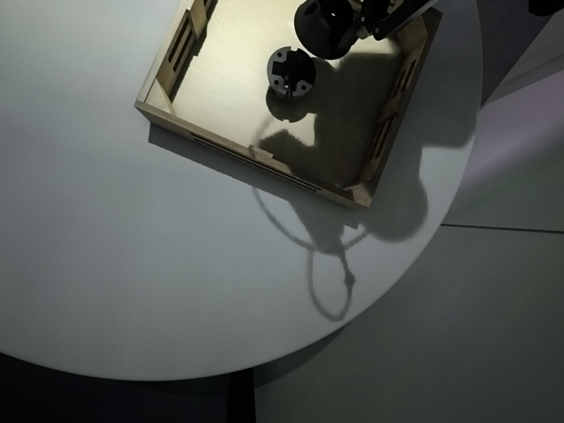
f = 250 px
1. Which is more close to camera, pixel (x=307, y=385) or pixel (x=282, y=170)?
(a) pixel (x=307, y=385) (b) pixel (x=282, y=170)
b
2. Which object lies further away from the lens, pixel (x=34, y=397) or pixel (x=304, y=242)?
(a) pixel (x=34, y=397) (b) pixel (x=304, y=242)
a
3. What's the distance from my viewpoint to pixel (x=133, y=365)?
(a) 7.0 centimeters (b) 3.2 centimeters (c) 32.7 centimeters (d) 15.1 centimeters
c
